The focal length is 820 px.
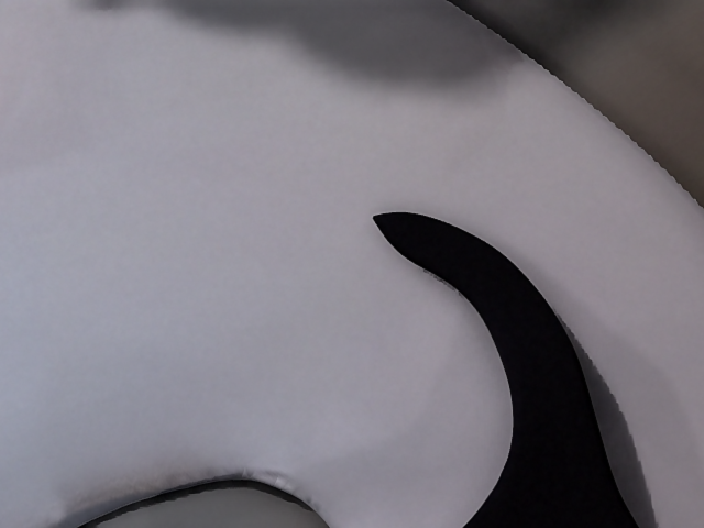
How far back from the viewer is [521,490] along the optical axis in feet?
0.953

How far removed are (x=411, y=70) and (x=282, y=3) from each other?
9.2 cm

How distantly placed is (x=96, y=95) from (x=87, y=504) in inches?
8.64

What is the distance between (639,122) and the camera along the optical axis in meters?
0.433

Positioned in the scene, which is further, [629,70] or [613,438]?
[629,70]

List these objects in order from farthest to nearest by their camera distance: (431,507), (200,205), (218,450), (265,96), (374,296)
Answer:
(265,96) → (200,205) → (374,296) → (218,450) → (431,507)

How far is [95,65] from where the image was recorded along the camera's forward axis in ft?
1.509

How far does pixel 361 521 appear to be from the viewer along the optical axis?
324mm

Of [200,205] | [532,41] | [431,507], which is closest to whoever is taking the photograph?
[431,507]

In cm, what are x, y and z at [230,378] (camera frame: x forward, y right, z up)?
(35.8, -5.3, -5.0)

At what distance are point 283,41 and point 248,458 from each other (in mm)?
235

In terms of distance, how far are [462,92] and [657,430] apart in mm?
199

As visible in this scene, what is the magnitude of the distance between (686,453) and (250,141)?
0.252 metres

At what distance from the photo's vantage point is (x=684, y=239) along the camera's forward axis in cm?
37.0

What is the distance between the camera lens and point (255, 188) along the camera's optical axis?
40.9cm

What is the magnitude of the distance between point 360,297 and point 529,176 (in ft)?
0.339

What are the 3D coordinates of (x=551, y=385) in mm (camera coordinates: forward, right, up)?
(313, 76, -46)

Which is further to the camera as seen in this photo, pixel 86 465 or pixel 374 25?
pixel 374 25

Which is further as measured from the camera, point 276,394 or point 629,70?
point 629,70

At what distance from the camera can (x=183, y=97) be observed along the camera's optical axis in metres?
0.443

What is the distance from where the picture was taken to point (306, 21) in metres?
0.466

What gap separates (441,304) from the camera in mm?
367

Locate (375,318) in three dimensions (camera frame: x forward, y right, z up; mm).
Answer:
(368, 11, -24)
